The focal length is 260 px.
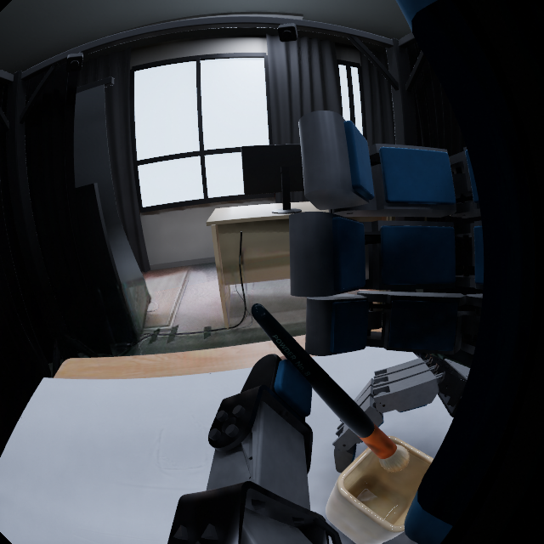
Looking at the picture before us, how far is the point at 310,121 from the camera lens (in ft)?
0.211

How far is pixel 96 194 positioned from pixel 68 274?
478 mm

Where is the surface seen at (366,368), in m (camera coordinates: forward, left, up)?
(0.434, -0.175, -0.178)

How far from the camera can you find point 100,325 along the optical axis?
1.221 meters

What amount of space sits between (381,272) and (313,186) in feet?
0.149

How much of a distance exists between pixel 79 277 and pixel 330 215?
59.70 inches

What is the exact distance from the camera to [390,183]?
84 millimetres

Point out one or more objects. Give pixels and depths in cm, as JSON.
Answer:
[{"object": "makeup brush", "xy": [399, 457], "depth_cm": 13.5}]

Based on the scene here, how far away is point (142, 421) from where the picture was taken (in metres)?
0.333

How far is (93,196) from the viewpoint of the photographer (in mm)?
1196

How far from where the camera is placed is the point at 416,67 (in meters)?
0.843

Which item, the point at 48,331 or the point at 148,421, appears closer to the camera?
the point at 148,421

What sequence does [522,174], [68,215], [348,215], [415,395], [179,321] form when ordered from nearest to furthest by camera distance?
[522,174] < [348,215] < [415,395] < [68,215] < [179,321]

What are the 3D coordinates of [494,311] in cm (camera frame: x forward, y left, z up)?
(1.5, -1.8, -0.3)

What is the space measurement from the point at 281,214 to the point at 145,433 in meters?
1.427

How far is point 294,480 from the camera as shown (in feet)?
0.202

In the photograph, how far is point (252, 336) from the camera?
167.6 centimetres
